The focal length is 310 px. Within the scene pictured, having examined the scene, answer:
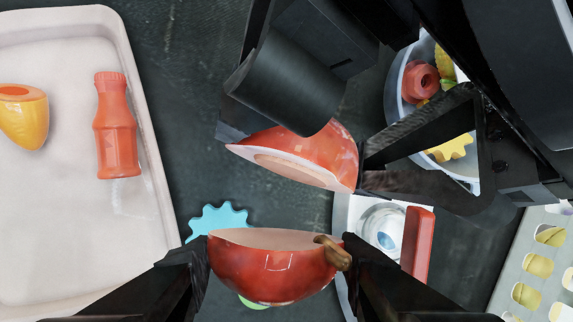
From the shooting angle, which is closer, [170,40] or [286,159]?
[286,159]

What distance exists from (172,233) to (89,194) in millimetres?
69

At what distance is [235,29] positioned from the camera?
241 millimetres

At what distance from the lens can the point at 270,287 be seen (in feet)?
0.34

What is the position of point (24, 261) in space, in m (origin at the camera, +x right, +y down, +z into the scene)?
(-0.194, 0.074, 0.227)

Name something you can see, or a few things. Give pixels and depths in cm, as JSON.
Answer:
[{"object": "red cylindrical toy", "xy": [111, 114], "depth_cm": 20.6}]

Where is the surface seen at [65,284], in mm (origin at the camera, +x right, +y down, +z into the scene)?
(-167, 93, 230)

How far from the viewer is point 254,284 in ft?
0.34

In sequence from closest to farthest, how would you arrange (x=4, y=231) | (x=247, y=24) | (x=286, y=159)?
(x=247, y=24)
(x=286, y=159)
(x=4, y=231)

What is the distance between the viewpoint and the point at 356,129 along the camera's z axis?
9.99 inches

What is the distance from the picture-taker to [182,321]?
10.9cm

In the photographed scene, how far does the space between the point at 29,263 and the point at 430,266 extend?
31.8 centimetres

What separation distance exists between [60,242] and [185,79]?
154 mm

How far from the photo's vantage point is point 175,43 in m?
0.24

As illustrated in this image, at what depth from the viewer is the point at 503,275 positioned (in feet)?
0.85

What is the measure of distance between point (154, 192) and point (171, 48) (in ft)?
0.36

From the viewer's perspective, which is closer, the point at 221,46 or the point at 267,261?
the point at 267,261

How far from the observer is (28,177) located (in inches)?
8.81
